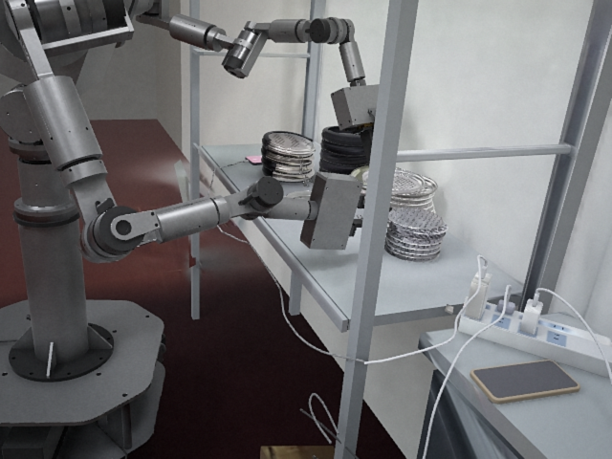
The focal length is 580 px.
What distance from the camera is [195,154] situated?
199.8 cm

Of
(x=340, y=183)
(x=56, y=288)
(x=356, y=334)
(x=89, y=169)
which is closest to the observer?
(x=89, y=169)

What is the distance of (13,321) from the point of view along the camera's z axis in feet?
5.23

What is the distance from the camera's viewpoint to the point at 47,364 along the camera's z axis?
1418mm

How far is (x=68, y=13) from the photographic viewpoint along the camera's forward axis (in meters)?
0.78

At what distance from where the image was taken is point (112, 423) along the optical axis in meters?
1.48

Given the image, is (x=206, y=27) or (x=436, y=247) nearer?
(x=436, y=247)

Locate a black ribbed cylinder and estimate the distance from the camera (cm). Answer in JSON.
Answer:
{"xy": [341, 148], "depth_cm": 157.5}

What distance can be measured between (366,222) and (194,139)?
1.25 meters

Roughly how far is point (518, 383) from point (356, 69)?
0.75 m

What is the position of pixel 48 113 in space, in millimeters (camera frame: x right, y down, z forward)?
(-338, -152, 757)

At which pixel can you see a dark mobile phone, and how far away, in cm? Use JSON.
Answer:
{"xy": [556, 380], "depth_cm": 85.4}

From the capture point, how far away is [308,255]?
120.2 cm

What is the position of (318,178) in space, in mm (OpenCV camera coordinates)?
(24, -96, 1085)

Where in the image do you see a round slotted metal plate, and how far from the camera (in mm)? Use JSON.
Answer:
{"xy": [283, 140], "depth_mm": 1615}

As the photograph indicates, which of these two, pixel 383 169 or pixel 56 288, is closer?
pixel 383 169

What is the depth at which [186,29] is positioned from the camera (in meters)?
1.48

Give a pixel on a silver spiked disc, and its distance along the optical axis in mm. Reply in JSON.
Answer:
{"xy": [425, 216], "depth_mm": 1243}

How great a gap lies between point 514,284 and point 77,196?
2.719ft

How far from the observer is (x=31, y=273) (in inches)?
52.45

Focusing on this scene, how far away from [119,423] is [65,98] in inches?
39.27
